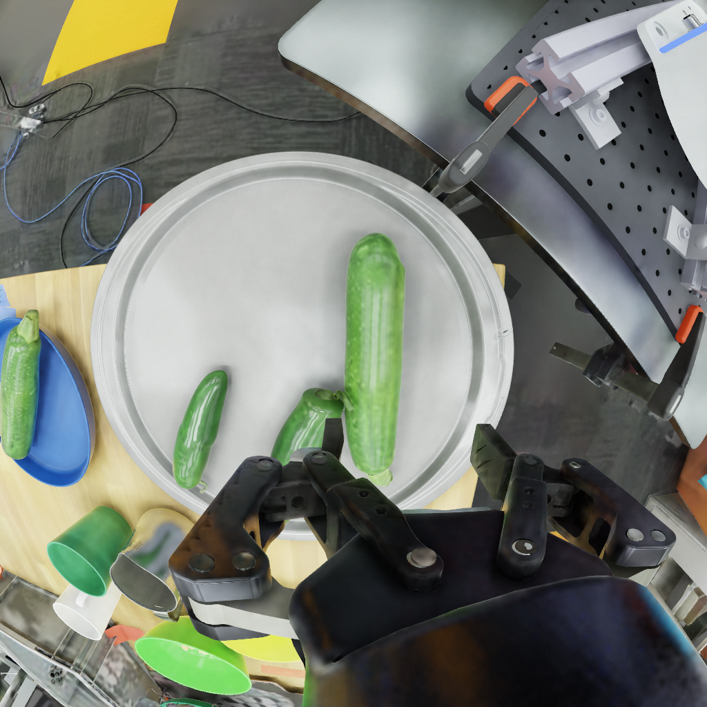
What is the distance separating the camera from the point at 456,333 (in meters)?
0.27

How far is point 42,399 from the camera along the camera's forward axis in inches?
10.68

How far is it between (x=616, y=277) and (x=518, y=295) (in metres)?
0.86

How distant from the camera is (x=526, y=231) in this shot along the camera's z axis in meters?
0.22

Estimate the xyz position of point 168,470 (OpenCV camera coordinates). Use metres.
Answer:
(-0.170, 0.107, 0.285)

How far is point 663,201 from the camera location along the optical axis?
20.3 centimetres

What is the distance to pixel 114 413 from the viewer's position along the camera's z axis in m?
0.27

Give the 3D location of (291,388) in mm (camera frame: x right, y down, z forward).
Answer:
(-48, 27, 275)

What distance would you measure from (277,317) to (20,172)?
154.7 cm

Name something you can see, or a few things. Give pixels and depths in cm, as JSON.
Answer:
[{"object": "green vegetable", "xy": [22, 365], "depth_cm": 21.8}, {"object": "large green zucchini", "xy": [366, 331], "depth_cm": 22.7}, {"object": "green cup", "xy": [83, 550], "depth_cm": 23.0}, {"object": "dark green pepper", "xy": [209, 399], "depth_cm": 25.1}]

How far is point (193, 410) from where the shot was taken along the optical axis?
0.826 ft

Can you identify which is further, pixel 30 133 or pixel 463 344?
pixel 30 133

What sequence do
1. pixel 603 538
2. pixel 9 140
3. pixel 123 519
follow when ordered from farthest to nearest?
1. pixel 9 140
2. pixel 123 519
3. pixel 603 538

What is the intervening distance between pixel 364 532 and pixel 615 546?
7.3 cm

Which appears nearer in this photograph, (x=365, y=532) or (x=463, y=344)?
(x=365, y=532)

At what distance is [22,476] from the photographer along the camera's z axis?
0.30 m

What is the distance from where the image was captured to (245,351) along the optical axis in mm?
267

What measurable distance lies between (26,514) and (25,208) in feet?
4.12
